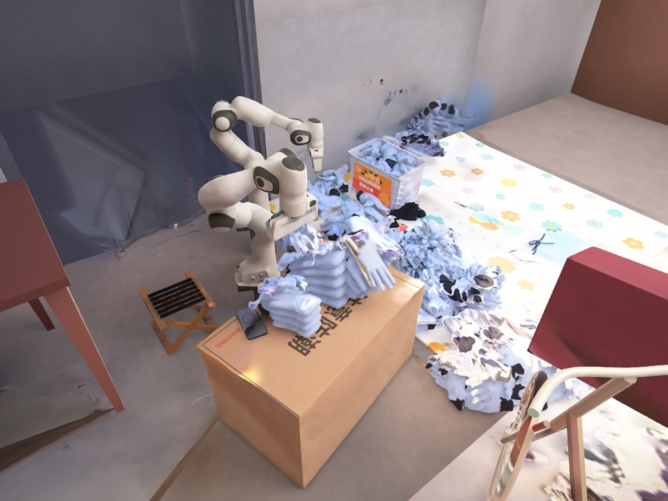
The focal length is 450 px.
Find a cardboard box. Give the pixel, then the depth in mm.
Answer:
(272, 400), 1433 mm

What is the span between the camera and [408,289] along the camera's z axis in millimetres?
1843

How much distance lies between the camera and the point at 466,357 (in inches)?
74.65

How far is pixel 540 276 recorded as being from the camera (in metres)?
2.605

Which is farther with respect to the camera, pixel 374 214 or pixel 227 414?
pixel 374 214

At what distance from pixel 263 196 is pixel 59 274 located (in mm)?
1274

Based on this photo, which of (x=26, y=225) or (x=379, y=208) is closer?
(x=26, y=225)

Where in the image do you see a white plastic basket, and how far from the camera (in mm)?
(372, 179), 3105 mm

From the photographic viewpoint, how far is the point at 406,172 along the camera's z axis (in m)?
3.015

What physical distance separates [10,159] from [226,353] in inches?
59.42

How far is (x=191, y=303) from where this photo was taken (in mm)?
2105

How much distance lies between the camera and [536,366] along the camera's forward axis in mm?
1928

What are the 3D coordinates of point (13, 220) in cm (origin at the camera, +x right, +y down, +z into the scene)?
(-113.2, -10.7, 160.3)

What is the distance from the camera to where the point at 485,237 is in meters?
2.892

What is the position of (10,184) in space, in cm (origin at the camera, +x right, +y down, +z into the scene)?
(-127.4, -25.8, 179.0)

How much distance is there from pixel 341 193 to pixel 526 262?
1.319 meters

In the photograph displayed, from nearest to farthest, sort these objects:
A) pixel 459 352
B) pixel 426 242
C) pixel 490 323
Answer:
pixel 459 352, pixel 490 323, pixel 426 242

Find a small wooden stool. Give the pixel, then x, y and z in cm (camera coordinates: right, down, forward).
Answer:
(175, 301), at (-74.0, 23.5, 211.3)

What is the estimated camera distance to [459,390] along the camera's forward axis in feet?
6.296

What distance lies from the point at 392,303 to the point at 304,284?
0.394 meters

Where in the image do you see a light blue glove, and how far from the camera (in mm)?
(297, 242), 1493 mm
